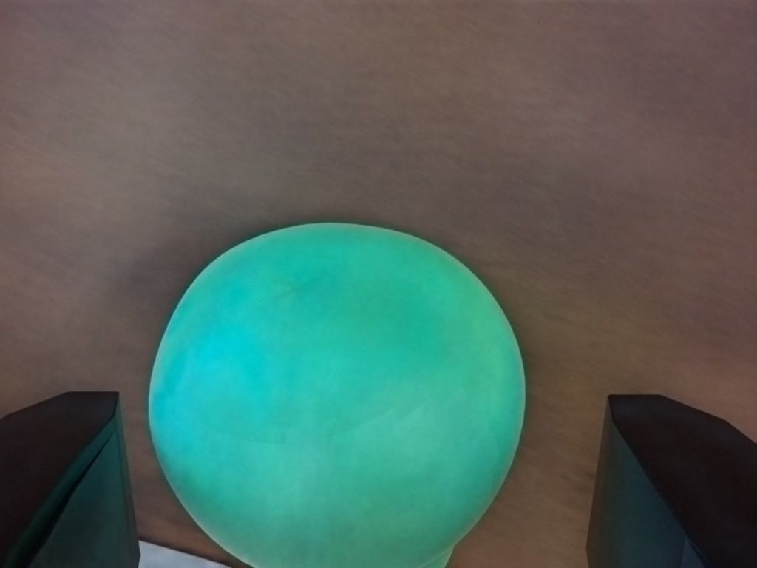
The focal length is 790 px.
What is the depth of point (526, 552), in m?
0.12
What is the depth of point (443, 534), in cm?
7.8
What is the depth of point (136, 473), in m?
0.12
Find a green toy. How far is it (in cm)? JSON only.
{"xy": [267, 400], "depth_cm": 7.2}
